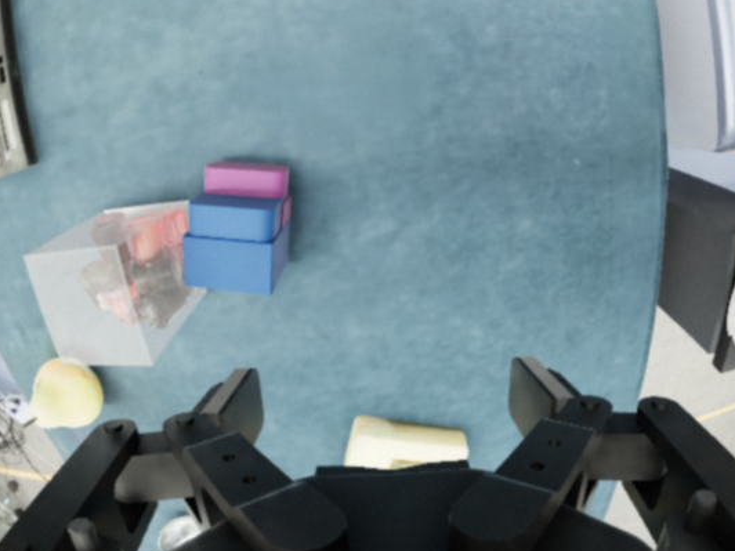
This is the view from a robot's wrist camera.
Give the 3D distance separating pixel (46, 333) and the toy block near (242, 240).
Approx. 12 in

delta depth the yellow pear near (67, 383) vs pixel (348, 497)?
Approx. 11 in

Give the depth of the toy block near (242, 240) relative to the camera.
Approx. 11 in

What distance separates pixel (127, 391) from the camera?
Approx. 16 in

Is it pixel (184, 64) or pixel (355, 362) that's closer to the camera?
Pixel (184, 64)

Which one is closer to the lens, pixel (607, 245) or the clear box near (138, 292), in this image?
The clear box near (138, 292)

